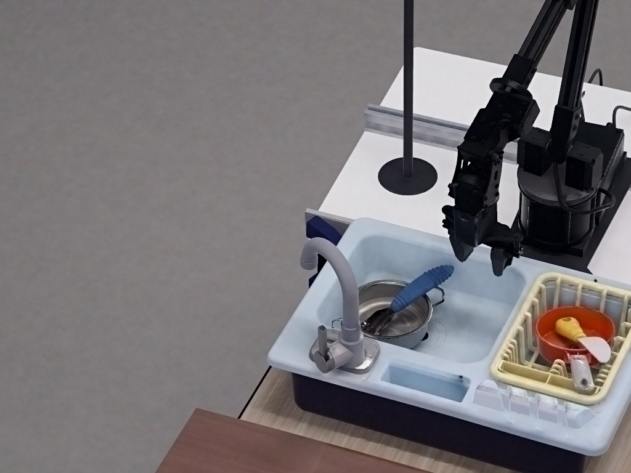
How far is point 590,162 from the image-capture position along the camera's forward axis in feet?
9.475

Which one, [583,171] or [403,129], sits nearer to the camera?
[583,171]

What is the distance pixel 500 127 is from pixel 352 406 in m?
0.356

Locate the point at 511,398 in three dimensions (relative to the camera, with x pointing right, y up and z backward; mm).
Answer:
(211, -174, -2686)

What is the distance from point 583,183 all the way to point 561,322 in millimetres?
181

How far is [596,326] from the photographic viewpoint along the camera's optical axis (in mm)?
2842

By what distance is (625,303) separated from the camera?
282.1 cm

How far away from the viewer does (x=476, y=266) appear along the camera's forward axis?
9.493 feet

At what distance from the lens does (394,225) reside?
293.4 centimetres

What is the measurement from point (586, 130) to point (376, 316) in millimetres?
386

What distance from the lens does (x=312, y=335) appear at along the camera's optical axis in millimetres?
2792

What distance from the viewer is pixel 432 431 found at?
2742 millimetres

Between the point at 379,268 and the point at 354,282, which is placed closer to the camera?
the point at 354,282

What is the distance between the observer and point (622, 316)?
9.288 feet

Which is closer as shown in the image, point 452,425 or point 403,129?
point 452,425

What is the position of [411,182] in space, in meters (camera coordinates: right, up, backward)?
(0.121, 0.068, -3.126)

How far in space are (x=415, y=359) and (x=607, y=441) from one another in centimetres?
23.8

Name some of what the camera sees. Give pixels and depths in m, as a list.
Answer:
- yellow-handled knife (566, 330): 2.814 m
- blue fork (421, 287): 2.872 m
- grey faucet (350, 353): 2.725 m
- pale yellow dish rack (517, 373): 2.749 m
